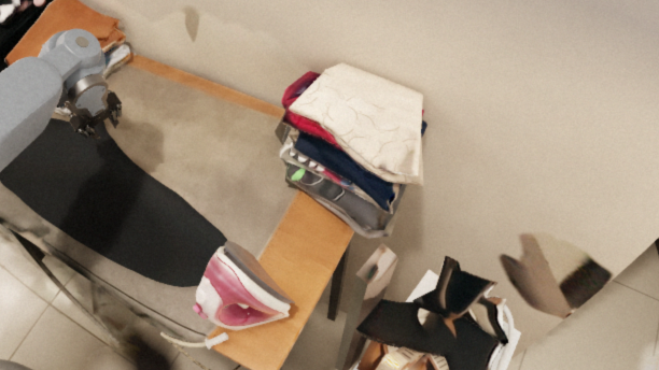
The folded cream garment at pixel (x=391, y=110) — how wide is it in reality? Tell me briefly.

I'd say 19.8 centimeters.

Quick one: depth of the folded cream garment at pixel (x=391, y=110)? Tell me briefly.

Somewhere near 75.8 centimeters.

